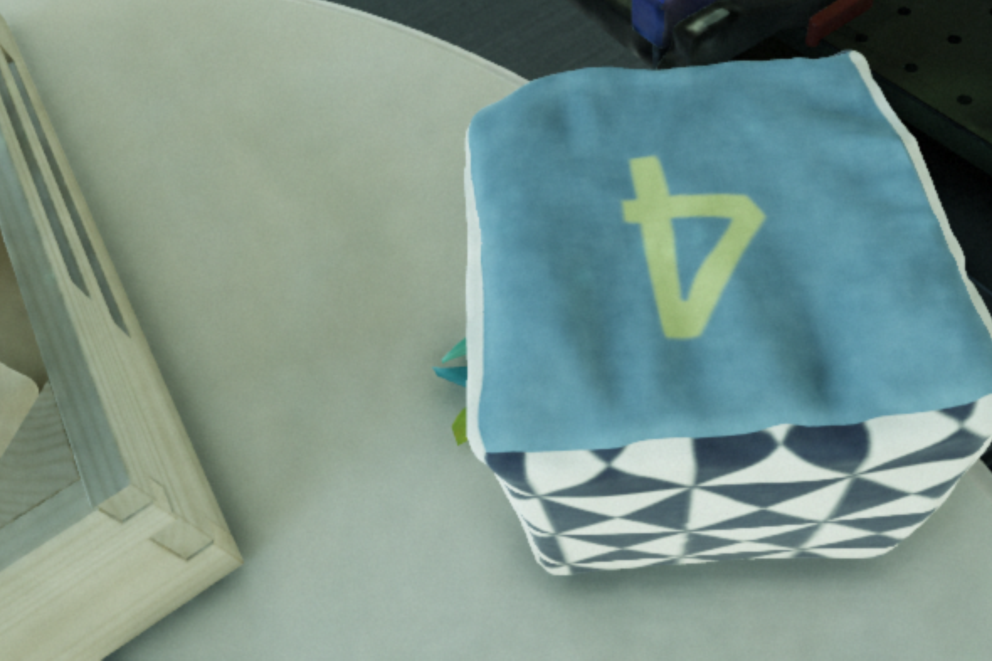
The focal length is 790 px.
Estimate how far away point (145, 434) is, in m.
0.185
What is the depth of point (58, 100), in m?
0.328
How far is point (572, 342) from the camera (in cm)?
12.2
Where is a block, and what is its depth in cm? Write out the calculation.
Pixel: (799, 379)
Endpoints: (465, 330), (980, 296)
Span in pixels = √((980 - 465)² + (330 - 296)²) = 516 px
Actual span ≈ 7.8 cm
Depth = focal length × actual span / span in pixels = 790 × 7.8 / 516 = 11.9 cm
